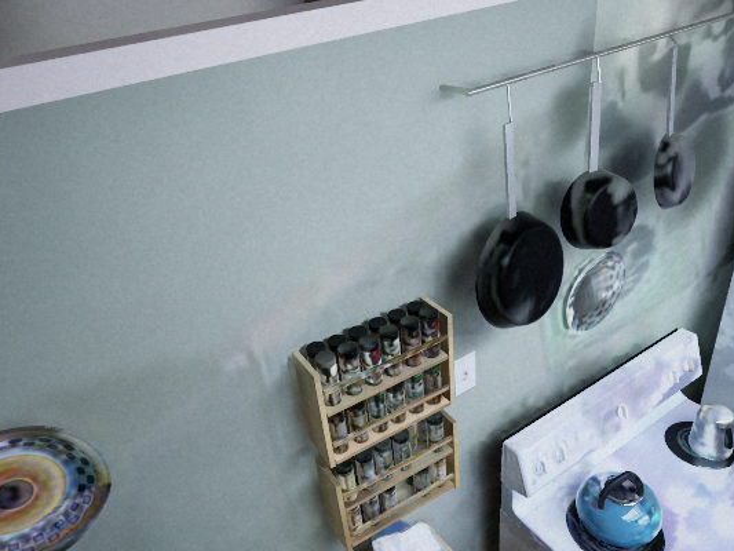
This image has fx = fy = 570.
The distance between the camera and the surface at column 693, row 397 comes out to 2411 mm.
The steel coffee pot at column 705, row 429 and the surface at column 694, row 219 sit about 649 mm from each other.
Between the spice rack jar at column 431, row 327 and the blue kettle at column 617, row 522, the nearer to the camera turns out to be the spice rack jar.
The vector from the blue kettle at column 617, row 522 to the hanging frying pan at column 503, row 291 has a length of 726 mm.
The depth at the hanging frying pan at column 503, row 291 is 1151 mm.
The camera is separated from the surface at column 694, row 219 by 1847 mm.
